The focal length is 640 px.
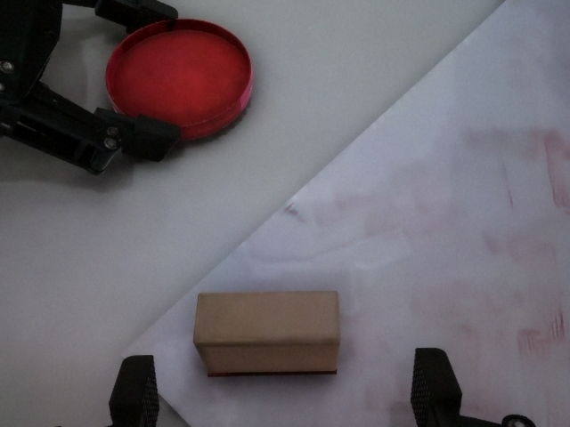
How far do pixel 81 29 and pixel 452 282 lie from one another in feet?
0.685

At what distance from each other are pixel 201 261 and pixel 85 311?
0.153ft

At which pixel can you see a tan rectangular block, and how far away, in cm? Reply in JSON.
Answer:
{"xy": [256, 348], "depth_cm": 19.9}

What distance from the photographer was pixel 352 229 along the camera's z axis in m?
0.254

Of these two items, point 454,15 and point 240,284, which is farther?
point 454,15

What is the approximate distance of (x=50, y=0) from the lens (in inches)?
9.95

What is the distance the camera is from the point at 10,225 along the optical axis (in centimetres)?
25.5

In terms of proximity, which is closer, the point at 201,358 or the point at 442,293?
the point at 201,358

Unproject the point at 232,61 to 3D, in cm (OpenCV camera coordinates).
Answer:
(-2.3, -6.8, 28.6)

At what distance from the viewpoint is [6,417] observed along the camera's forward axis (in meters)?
0.218

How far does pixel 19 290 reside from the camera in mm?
241

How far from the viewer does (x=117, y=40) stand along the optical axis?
0.306 m

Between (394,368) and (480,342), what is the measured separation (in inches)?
1.31

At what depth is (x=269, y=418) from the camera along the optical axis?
0.710 feet

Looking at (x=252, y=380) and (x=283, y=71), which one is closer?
(x=252, y=380)

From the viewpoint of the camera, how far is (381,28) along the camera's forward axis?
312mm

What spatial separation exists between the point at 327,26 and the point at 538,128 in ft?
0.360

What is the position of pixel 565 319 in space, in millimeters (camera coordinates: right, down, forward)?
(103, 39, 236)
